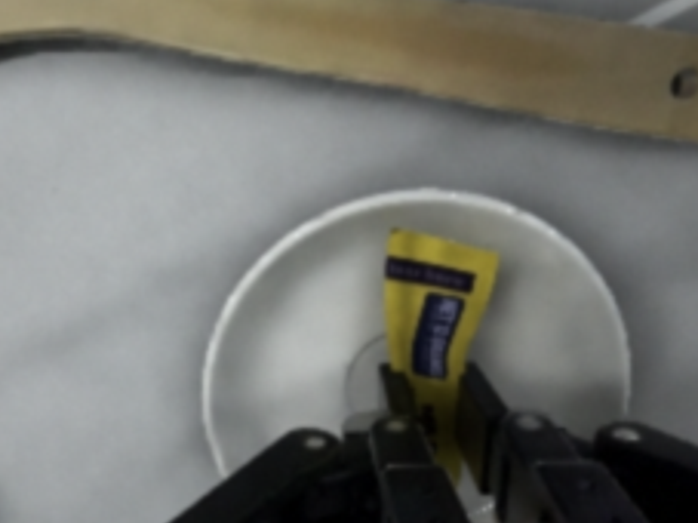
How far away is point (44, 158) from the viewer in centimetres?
15.9

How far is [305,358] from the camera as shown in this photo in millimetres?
168

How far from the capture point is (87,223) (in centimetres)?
16.3

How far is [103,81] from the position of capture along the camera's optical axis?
0.156m

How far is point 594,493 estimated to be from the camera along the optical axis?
92 mm

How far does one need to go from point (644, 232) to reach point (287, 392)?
0.115 meters

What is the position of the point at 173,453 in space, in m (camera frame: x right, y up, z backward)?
(-0.060, -0.065, -0.179)

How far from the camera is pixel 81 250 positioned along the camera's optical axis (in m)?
0.164

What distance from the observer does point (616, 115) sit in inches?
6.19

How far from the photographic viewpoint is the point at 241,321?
153 millimetres

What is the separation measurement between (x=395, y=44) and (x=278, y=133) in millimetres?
38

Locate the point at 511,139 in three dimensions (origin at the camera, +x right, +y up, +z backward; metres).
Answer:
(0.044, 0.032, -0.166)

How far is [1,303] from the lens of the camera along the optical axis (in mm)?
166

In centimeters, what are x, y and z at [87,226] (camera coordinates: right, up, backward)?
(-7.8, 0.9, -16.3)
